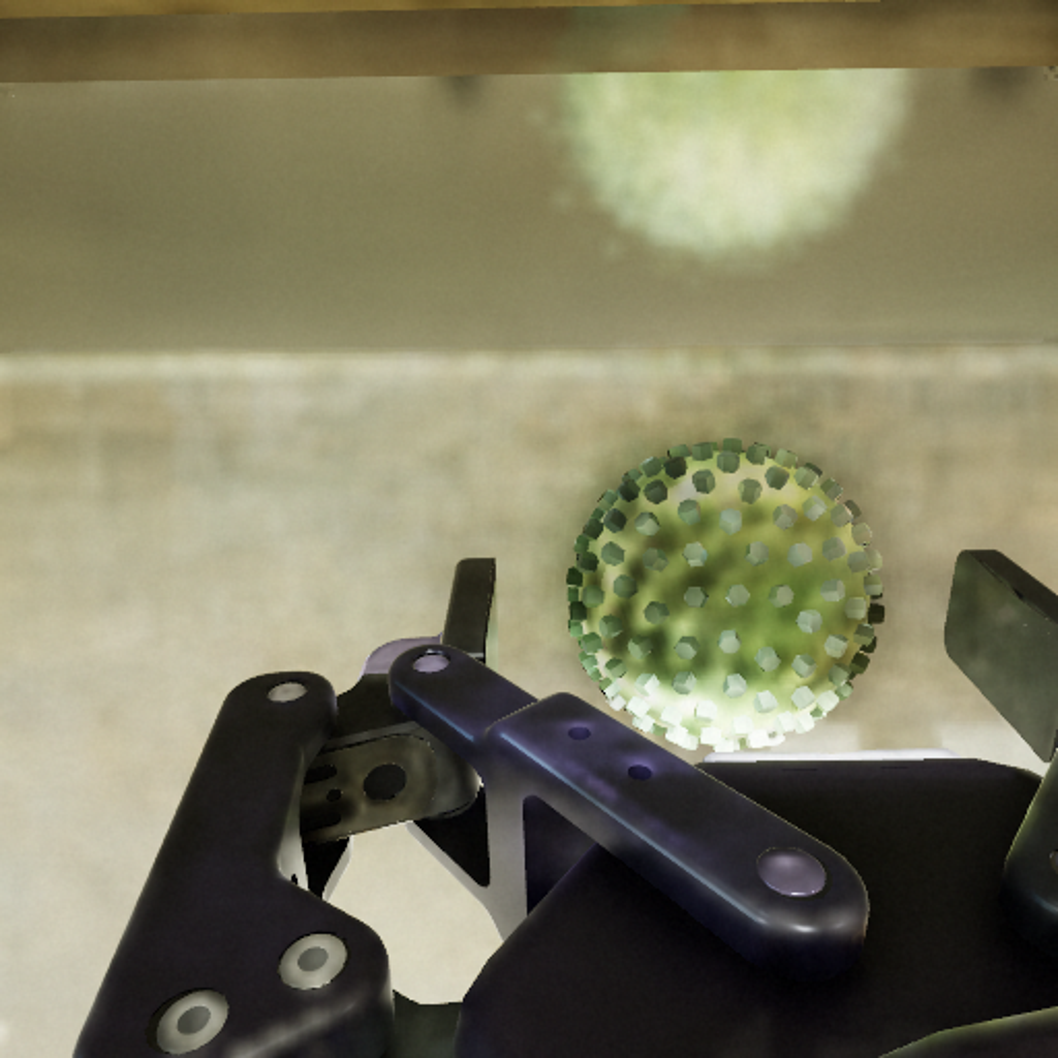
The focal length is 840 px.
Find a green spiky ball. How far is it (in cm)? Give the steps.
Location: (749, 651)
Edge pixels: (570, 601), (881, 588)
Size in the image = √((881 - 570)² + (601 - 588)²) = 311 px
Actual size ≈ 6.1 cm
Distance = focal length × actual size / size in the image = 840 × 6.1 / 311 = 16.5 cm
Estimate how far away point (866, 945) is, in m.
0.07
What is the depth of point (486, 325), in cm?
15.0
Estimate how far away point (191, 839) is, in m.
0.08
